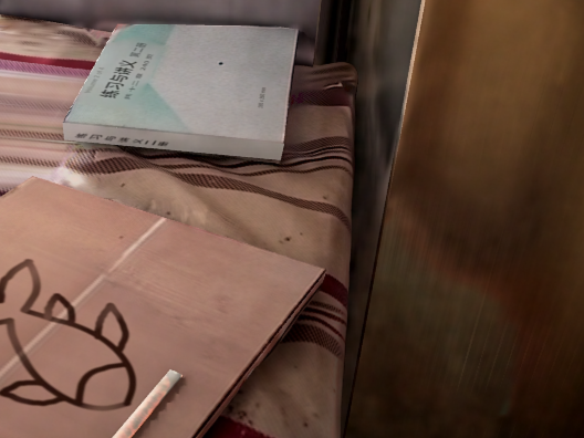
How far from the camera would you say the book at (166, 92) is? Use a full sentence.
From the viewpoint of this photo, the book at (166, 92) is 53.0 cm away.
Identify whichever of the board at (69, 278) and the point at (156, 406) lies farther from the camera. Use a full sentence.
Of the board at (69, 278) and the point at (156, 406), the more distant from the viewpoint is the board at (69, 278).
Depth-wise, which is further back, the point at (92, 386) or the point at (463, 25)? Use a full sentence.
Out of the point at (92, 386) and the point at (463, 25), the one further from the camera is the point at (463, 25).
